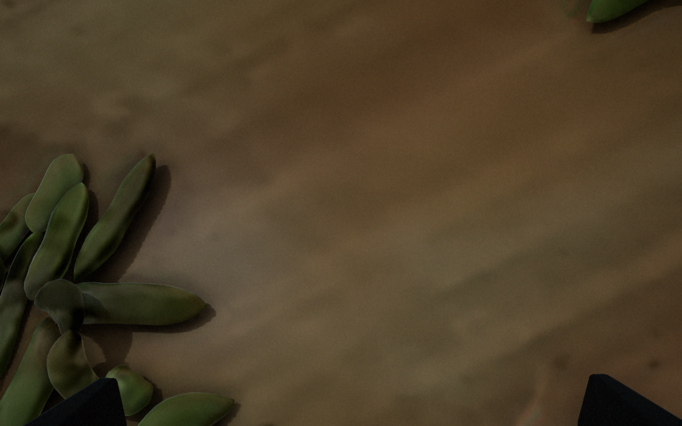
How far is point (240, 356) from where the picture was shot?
16.9cm

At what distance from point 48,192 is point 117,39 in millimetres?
74

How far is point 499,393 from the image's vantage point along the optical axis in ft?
0.501

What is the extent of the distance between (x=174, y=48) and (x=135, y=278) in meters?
0.095

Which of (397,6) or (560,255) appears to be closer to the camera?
(560,255)

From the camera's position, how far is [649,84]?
18.3cm

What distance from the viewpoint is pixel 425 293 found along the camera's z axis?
0.167 m

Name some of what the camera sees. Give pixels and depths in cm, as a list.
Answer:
- pod (146, 301): 17.1 cm

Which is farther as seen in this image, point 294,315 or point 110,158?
point 110,158

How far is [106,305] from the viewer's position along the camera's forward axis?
173mm

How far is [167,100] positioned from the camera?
214 mm

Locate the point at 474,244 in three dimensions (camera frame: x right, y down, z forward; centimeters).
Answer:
(4.0, 1.0, 17.1)

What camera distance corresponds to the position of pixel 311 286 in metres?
0.174

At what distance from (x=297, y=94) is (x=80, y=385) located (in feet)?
0.386

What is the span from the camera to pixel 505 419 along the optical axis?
0.491 ft

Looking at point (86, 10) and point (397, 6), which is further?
point (86, 10)

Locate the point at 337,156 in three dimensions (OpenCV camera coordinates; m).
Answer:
(-0.001, -0.019, 0.191)

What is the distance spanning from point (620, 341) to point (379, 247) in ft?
0.234
